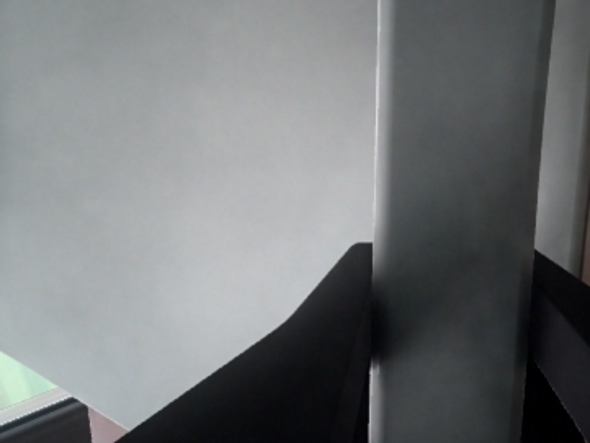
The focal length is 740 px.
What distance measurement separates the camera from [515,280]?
3.10 inches

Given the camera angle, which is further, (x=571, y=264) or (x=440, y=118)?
(x=571, y=264)

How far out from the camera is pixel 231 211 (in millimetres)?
197

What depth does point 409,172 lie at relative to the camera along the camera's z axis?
7.8 centimetres

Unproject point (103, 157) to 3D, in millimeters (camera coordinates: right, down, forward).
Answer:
(-58, -19, 237)

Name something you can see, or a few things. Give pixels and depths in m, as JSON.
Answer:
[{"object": "wavy panel", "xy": [443, 102], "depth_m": 0.076}]

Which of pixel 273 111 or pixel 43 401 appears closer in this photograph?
pixel 273 111

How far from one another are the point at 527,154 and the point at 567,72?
0.06 meters

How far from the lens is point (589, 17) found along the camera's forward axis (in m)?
0.12

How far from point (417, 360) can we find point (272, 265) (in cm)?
10.9

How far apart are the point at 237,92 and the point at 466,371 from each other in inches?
4.72

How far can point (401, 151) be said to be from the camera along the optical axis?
78mm

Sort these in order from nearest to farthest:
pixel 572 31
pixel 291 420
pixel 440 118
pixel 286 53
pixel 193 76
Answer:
pixel 291 420, pixel 440 118, pixel 572 31, pixel 286 53, pixel 193 76

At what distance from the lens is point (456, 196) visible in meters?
0.08

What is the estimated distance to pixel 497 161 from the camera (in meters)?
0.08

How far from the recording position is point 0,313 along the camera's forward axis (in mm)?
318

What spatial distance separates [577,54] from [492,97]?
56mm

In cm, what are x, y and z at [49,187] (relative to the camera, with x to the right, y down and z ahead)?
(-8.3, -1.2, 26.6)
